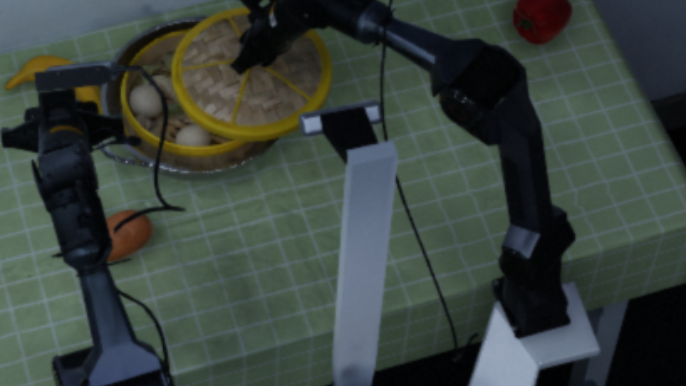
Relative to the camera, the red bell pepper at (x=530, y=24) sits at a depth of 2.9 m.
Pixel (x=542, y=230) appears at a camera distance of 2.5 m.
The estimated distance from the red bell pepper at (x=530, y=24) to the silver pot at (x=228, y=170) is 0.5 m.
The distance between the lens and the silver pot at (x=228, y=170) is 2.7 m.
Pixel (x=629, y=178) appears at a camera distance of 2.8 m.
